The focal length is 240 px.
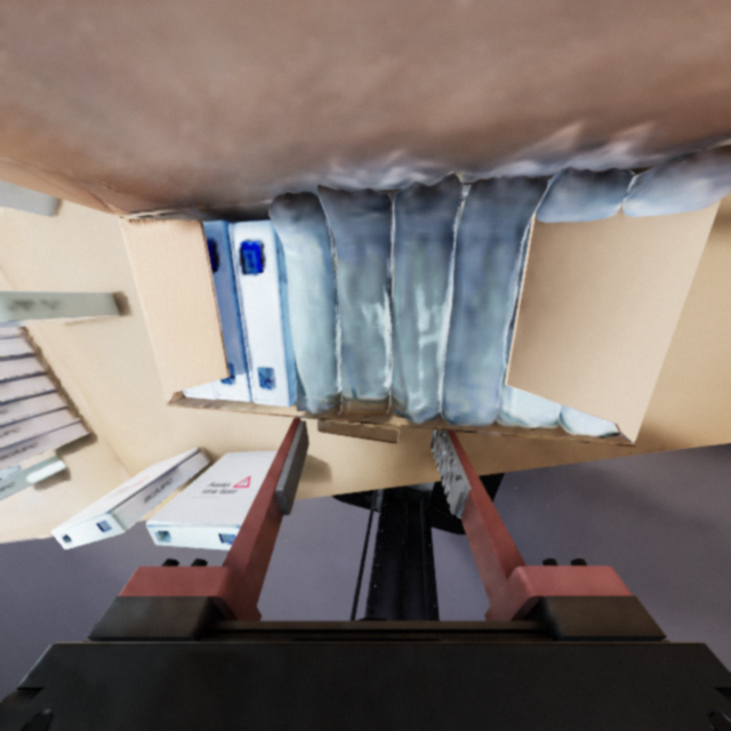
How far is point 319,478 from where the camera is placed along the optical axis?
24.3 cm

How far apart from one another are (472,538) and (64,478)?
0.519m

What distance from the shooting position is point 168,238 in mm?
97

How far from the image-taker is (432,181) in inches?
2.95

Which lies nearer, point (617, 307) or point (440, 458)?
point (617, 307)

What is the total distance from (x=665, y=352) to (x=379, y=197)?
0.362 feet

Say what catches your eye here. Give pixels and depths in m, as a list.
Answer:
- pale blue packet [589,193]: 0.068 m

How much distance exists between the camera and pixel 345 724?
0.135ft

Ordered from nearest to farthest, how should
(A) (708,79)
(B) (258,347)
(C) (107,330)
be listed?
1. (A) (708,79)
2. (B) (258,347)
3. (C) (107,330)

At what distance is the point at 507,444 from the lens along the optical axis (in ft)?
0.647

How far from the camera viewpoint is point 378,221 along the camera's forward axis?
8.3cm

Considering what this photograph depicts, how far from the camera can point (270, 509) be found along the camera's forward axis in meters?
0.088

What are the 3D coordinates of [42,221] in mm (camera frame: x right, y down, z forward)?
(-299, -134, 219)

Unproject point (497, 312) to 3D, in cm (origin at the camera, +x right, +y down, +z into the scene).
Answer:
(5.0, -2.0, 8.9)

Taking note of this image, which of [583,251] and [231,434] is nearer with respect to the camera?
[583,251]

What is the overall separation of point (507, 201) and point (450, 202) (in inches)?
0.66

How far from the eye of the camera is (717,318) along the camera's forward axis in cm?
14.9

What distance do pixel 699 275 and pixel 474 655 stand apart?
0.777 feet
